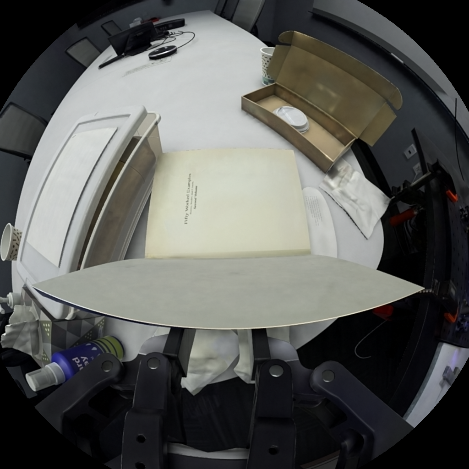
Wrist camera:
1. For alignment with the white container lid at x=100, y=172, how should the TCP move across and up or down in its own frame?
left by 161 mm, then up by 89 mm
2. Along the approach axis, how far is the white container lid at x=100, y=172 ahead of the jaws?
117 mm
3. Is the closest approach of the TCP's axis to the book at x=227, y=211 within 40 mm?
yes
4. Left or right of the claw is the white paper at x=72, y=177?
left
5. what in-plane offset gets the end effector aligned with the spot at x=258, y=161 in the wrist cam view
right by 46 mm, then up by 94 mm
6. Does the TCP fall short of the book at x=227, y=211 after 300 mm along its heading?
no
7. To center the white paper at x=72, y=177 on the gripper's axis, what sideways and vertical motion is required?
left by 229 mm, then up by 92 mm
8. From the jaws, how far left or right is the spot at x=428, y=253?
right by 293 mm
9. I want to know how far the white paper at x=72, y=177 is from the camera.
183 mm
